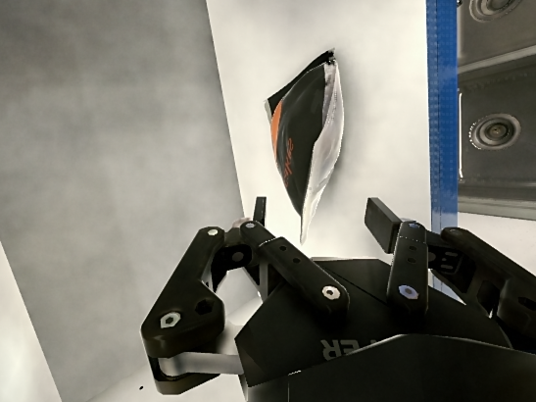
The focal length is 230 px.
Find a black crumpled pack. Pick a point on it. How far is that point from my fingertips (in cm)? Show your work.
Where the fingertips would meet: pixel (315, 205), depth ≈ 17.6 cm
Black crumpled pack: pixel (307, 142), depth ≈ 19.8 cm
Ahead = object depth − fingertip depth = 19.8 − 17.6 = 2.2 cm
Right of the fingertips ≈ -0.3 cm
Down from the fingertips ≈ -5.1 cm
Total distance = √(ahead² + right² + down²) = √(2.2² + (-0.3)² + (-5.1)²) = 5.6 cm
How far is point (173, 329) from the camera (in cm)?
6.6
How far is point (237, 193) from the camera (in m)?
0.448
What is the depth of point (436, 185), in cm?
19.6
